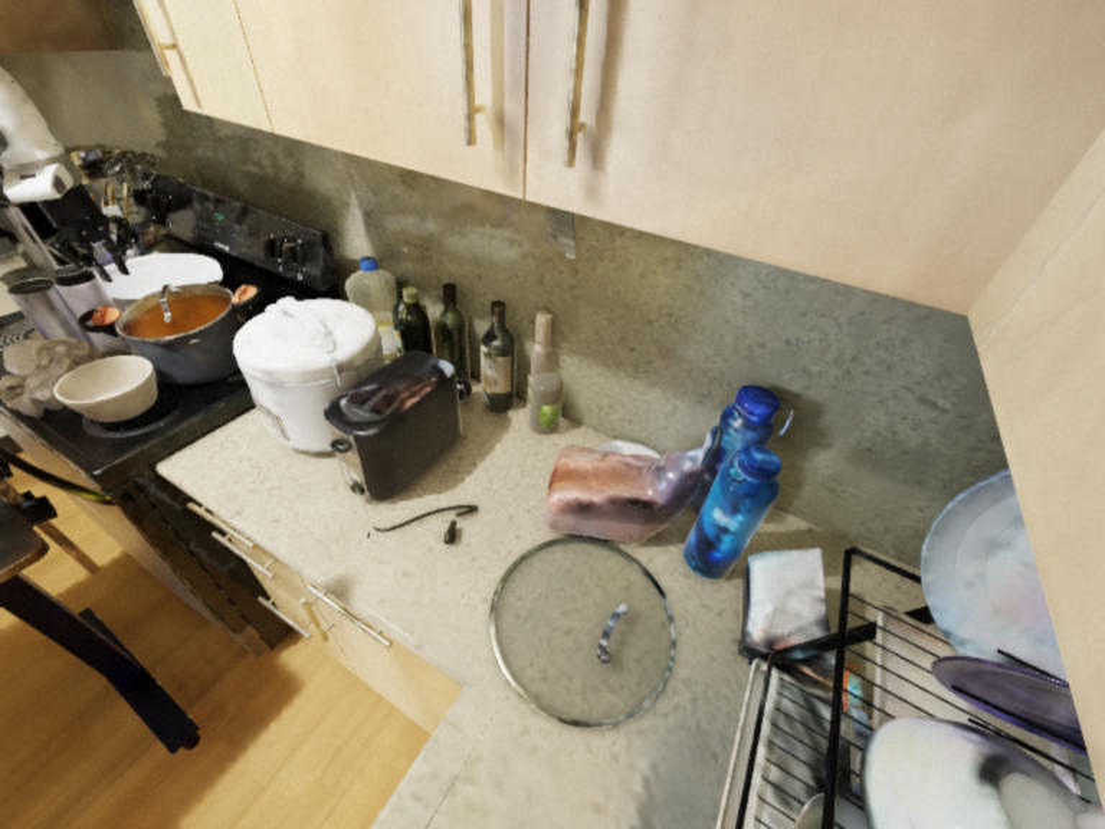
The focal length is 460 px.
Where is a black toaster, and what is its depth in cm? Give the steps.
Location: (389, 403)
Edges: (338, 464), (457, 385)
Size in pixels = sqrt((457 - 338)^2 + (464 - 385)^2) = 143 px
Actual size ≈ 27.2 cm
Distance from the camera = focal length * actual size / size in pixels = 460 * 27.2 / 143 = 87.5 cm
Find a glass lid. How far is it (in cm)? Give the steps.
Location: (605, 636)
Edges: (582, 537), (582, 727)
Size in pixels = 727 - 537 = 190 px
Actual size ≈ 29.9 cm
Distance from the camera = focal length * actual size / size in pixels = 460 * 29.9 / 190 = 72.4 cm
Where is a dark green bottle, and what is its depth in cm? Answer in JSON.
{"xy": [494, 370], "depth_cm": 104.5}
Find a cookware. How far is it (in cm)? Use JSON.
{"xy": [154, 314], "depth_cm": 98.2}
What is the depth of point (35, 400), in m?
0.93
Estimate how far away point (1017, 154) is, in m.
0.33
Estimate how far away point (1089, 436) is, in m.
0.21
